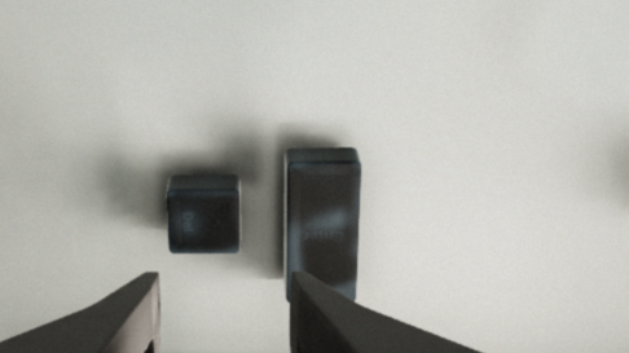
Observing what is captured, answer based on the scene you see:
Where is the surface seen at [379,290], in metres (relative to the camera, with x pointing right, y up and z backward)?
(0.015, -0.027, -0.196)

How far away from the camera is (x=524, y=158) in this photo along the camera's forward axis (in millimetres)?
185

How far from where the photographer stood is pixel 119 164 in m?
0.177

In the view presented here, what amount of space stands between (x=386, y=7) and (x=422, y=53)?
0.042 ft

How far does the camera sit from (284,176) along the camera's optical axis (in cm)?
18.2

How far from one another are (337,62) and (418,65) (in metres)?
0.017

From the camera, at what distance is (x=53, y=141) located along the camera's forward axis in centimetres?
17.3

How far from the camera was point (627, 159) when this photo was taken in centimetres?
18.7

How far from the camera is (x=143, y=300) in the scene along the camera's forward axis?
0.129 m

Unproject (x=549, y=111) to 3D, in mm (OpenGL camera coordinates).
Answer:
(50, 14, -181)

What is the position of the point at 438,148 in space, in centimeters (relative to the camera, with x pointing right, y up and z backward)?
(2.7, 0.6, -18.2)

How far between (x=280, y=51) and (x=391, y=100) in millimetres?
27

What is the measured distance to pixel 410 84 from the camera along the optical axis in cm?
17.5

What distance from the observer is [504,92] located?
0.178m

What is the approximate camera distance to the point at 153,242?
18.6cm

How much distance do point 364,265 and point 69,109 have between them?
0.077m
